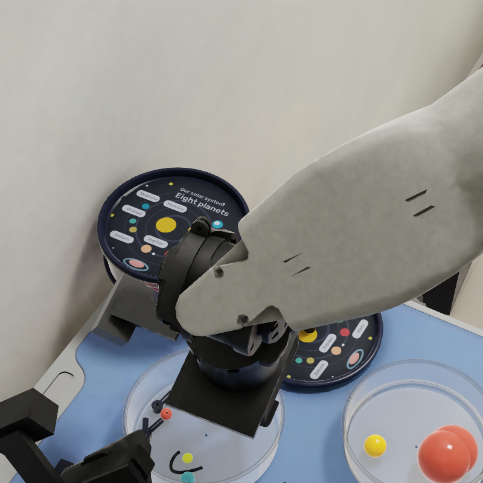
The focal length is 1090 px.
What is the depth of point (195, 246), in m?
0.62
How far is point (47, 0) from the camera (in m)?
0.73
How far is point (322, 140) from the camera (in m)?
1.42
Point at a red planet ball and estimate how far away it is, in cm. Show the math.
Position in the image: (450, 454)
Edges: (422, 473), (472, 435)
Span in pixels = √((472 - 422)² + (473 - 435)²) = 63 px
Actual span ≈ 4.9 cm
Distance = focal length · actual span / span in pixels = 1090 · 4.9 / 63 = 84.8 cm
